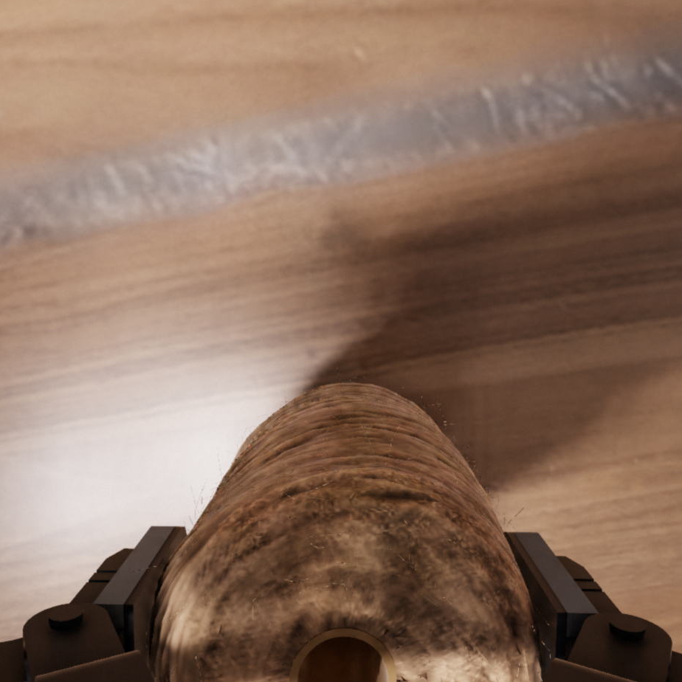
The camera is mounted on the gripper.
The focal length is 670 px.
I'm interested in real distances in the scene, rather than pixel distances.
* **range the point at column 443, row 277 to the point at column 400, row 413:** 7.3 centimetres
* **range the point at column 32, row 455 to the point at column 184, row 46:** 14.7 centimetres
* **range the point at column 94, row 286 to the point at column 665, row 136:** 19.0 centimetres
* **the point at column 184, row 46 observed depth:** 21.4 centimetres
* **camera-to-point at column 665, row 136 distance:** 21.2 centimetres
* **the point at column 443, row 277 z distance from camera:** 22.0 centimetres
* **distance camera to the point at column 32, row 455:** 23.2 centimetres
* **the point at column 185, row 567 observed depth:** 11.4 centimetres
